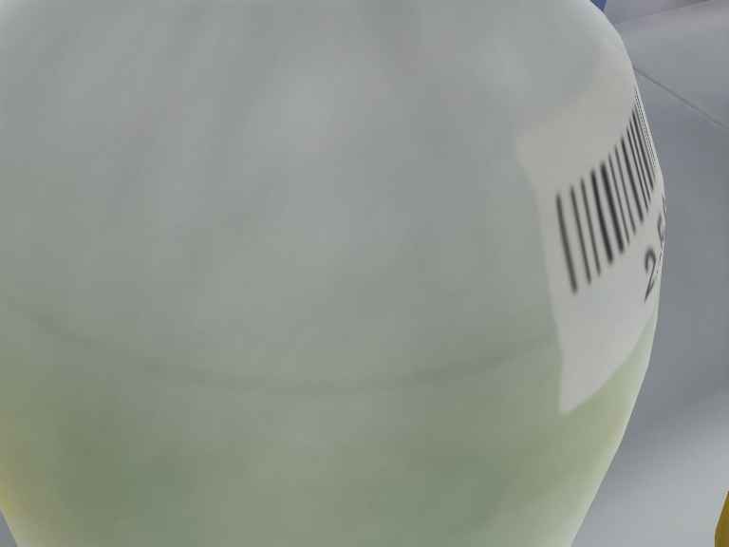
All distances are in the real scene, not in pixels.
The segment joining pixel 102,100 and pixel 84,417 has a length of 0.7 inches.
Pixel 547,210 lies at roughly 1.8 inches from the camera.
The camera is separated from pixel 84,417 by 1.8 inches.
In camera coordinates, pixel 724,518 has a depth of 3.8 inches.
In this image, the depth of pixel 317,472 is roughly 1.8 inches.
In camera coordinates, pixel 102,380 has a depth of 1.7 inches.
